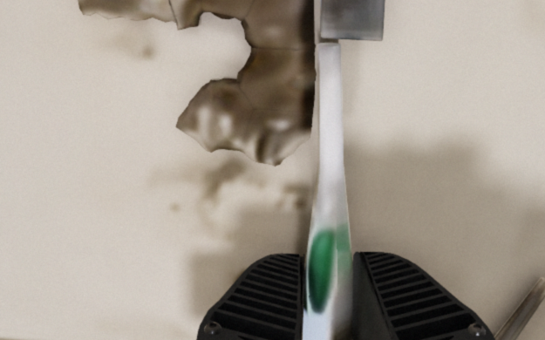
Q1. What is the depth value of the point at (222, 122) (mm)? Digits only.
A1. 180

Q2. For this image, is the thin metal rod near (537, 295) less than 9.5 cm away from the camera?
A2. nope

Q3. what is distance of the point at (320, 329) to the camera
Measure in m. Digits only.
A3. 0.175

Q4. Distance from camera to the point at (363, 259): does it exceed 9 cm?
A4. yep

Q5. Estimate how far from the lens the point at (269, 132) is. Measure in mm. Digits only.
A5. 182

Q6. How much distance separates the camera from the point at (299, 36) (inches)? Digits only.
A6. 6.7

